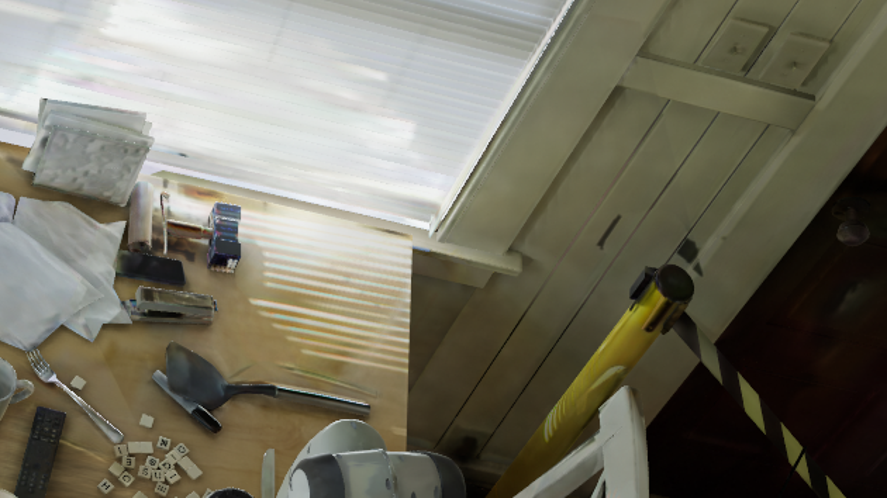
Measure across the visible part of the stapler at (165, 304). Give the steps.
Actual size ≈ 14.9 cm
Edges: (121, 302), (216, 308)
Size in the image = √((216 − 121)² + (308 − 302)²) = 95 px
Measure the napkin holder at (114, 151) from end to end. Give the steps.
Actual size ≈ 17.4 cm
Edges: (35, 137), (143, 161)
Size in the image = √((143 − 35)² + (161 − 137)²) = 111 px
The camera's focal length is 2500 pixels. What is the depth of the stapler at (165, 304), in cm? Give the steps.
Depth = focal length × actual size / size in the image = 2500 × 14.9 / 95 = 392.1 cm
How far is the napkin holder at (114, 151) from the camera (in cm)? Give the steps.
Depth = focal length × actual size / size in the image = 2500 × 17.4 / 111 = 391.9 cm
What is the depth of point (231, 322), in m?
3.96
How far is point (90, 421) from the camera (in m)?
3.77
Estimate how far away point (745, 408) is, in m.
3.91
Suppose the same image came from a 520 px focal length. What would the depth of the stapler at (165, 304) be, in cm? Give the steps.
Depth = focal length × actual size / size in the image = 520 × 14.9 / 95 = 81.6 cm
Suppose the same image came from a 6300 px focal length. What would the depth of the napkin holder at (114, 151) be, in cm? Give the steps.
Depth = focal length × actual size / size in the image = 6300 × 17.4 / 111 = 987.6 cm
